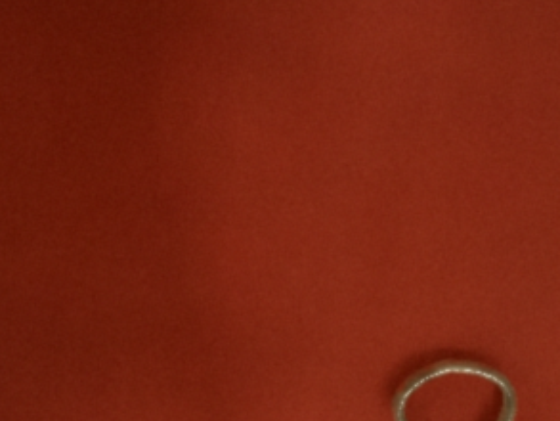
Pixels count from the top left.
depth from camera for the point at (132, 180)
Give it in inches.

4.5 inches

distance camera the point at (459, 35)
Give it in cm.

11.1 centimetres

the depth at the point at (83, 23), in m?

0.111 metres

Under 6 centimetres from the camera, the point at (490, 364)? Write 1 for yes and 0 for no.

0

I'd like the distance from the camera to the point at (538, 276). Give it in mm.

116 millimetres

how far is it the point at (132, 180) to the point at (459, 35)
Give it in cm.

2.7 centimetres

